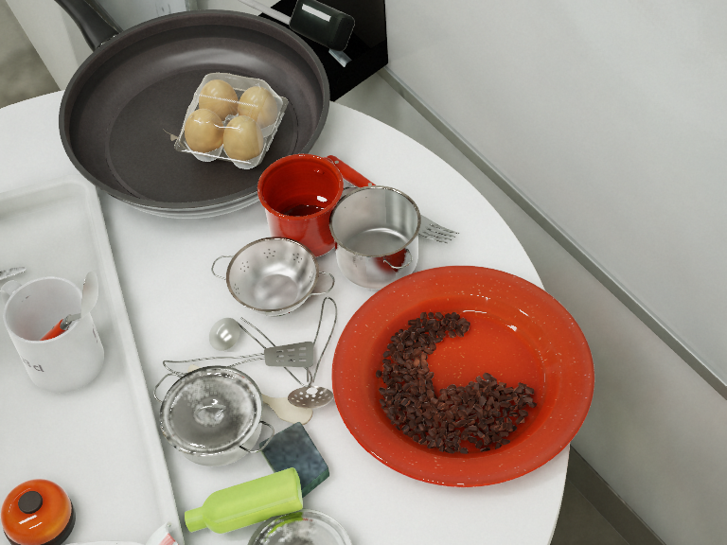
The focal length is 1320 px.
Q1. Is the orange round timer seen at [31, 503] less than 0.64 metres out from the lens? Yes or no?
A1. No

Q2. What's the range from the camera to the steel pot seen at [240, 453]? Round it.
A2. Approximately 1.3 metres

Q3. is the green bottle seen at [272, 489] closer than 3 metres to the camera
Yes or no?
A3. Yes

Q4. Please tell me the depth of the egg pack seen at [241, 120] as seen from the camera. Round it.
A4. Approximately 1.5 metres

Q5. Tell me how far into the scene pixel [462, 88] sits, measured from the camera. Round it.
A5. Approximately 1.7 metres

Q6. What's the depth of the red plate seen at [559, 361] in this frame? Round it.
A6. Approximately 1.3 metres

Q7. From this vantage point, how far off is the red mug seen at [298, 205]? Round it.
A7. Approximately 1.5 metres

